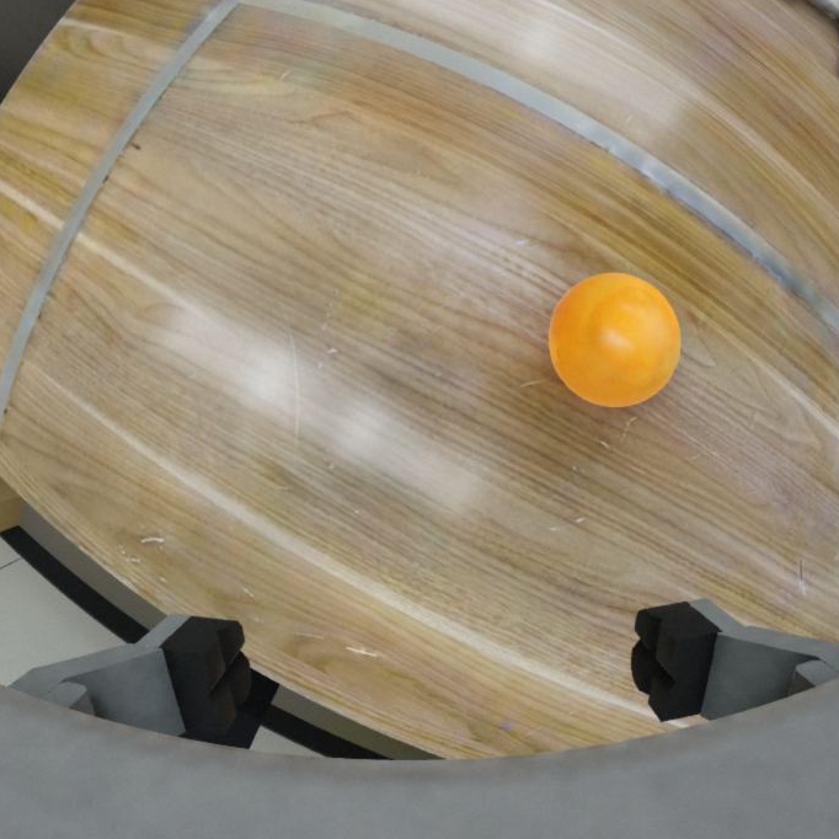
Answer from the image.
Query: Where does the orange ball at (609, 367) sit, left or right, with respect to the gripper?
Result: Right.
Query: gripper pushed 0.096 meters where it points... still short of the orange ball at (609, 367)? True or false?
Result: True.
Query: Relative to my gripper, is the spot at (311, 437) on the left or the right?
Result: Left.
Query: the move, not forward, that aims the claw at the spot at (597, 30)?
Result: 0.124 meters right, 0.341 meters up.
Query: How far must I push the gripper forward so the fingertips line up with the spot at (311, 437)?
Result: 0.222 meters.
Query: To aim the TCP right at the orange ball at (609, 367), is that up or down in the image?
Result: Up.
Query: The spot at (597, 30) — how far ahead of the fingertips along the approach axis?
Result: 0.215 meters.
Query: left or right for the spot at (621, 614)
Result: Right.
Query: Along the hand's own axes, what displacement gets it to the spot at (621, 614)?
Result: 0.134 meters right, 0.109 meters down, 0.226 meters forward.
